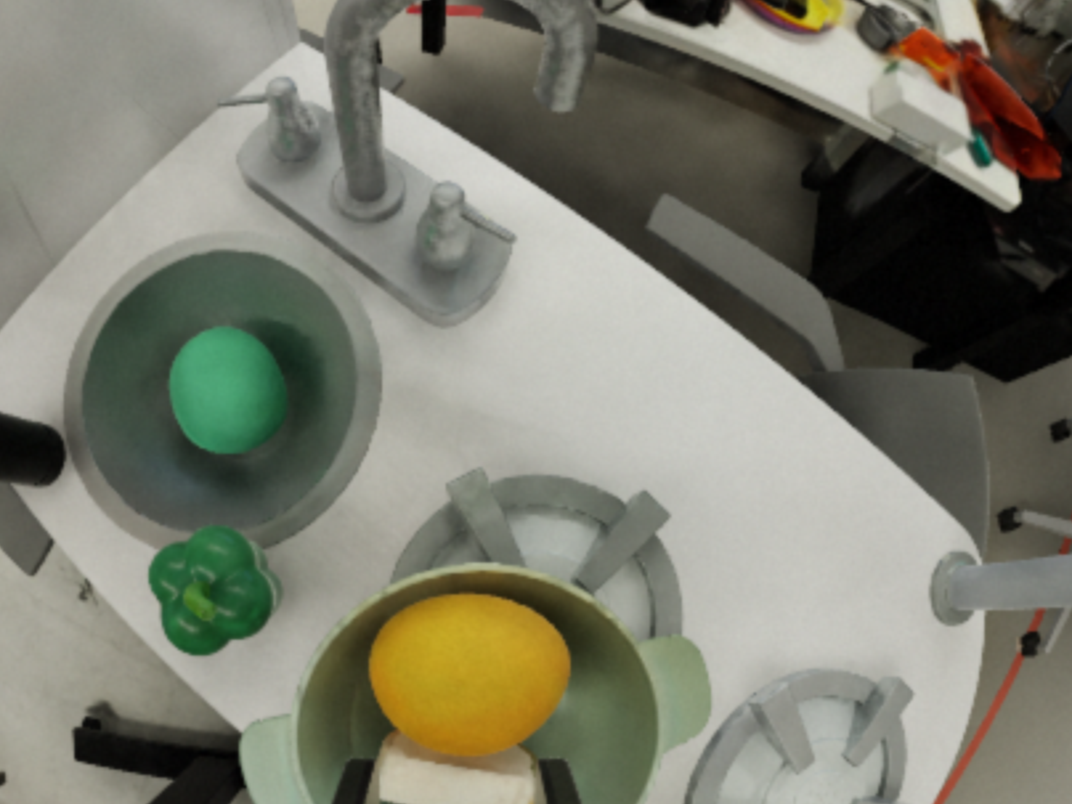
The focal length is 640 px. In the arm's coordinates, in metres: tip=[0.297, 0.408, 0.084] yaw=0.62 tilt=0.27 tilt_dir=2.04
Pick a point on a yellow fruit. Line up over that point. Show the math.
Yellow fruit: at (449, 680)
Going straight down, the gripper lands at: (448, 731)
Gap right in the picture: about 0.000 m
Gap up in the picture: about 0.017 m
Picture right, in the arm's axes = (cos(yaw), sin(yaw)) = (cos(0.62), sin(0.62)) = (0.814, 0.581)
Picture up, in the arm's axes = (-sin(yaw), cos(yaw)) = (-0.581, 0.814)
Move = gap right * picture right + gap up * picture up = 0.000 * (0.814, 0.581) + 0.017 * (-0.581, 0.814) = (-0.010, 0.014) m
Goal = tip + move = (0.297, 0.408) + (-0.010, 0.014) = (0.287, 0.422) m
Length of the move = sqrt((-0.010)^2 + 0.014^2) = 0.017 m
Lined up before moving (within 0.02 m)? 0.017 < 0.02, so yes
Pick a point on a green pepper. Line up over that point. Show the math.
Green pepper: at (189, 582)
Going straight down, the gripper lands at: (448, 731)
Gap right in the picture: about -0.093 m
Gap up in the picture: about 0.039 m
Picture right, in the arm's axes = (cos(yaw), sin(yaw)) = (cos(0.62), sin(0.62)) = (0.814, 0.581)
Picture up, in the arm's axes = (-sin(yaw), cos(yaw)) = (-0.581, 0.814)
Move = gap right * picture right + gap up * picture up = -0.093 * (0.814, 0.581) + 0.039 * (-0.581, 0.814) = (-0.098, -0.022) m
Goal = tip + move = (0.297, 0.408) + (-0.098, -0.022) = (0.199, 0.386) m
Length of the move = sqrt((-0.098)^2 + (-0.022)^2) = 0.100 m
Lined up before moving (within 0.02 m)? 0.100 >= 0.02, so no
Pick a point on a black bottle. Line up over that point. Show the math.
Black bottle: at (27, 452)
Going straight down, the gripper lands at: (448, 731)
Gap right in the picture: about -0.186 m
Gap up in the picture: about 0.086 m
Picture right, in the arm's axes = (cos(yaw), sin(yaw)) = (cos(0.62), sin(0.62)) = (0.814, 0.581)
Picture up, in the arm's axes = (-sin(yaw), cos(yaw)) = (-0.581, 0.814)
Move = gap right * picture right + gap up * picture up = -0.186 * (0.814, 0.581) + 0.086 * (-0.581, 0.814) = (-0.201, -0.038) m
Goal = tip + move = (0.297, 0.408) + (-0.201, -0.038) = (0.096, 0.370) m
Length of the move = sqrt((-0.201)^2 + (-0.038)^2) = 0.205 m
Lined up before moving (within 0.02 m)? 0.205 >= 0.02, so no
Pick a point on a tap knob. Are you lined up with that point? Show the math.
Tap knob: at (285, 115)
Going straight down, the gripper lands at: (448, 731)
Gap right in the picture: about -0.076 m
Gap up in the picture: about 0.247 m
Picture right, in the arm's axes = (cos(yaw), sin(yaw)) = (cos(0.62), sin(0.62)) = (0.814, 0.581)
Picture up, in the arm's axes = (-sin(yaw), cos(yaw)) = (-0.581, 0.814)
Move = gap right * picture right + gap up * picture up = -0.076 * (0.814, 0.581) + 0.247 * (-0.581, 0.814) = (-0.205, 0.157) m
Goal = tip + move = (0.297, 0.408) + (-0.205, 0.157) = (0.092, 0.565) m
Length of the move = sqrt((-0.205)^2 + 0.157^2) = 0.258 m
Lined up (within 0.02 m)? 0.258 >= 0.02, so no
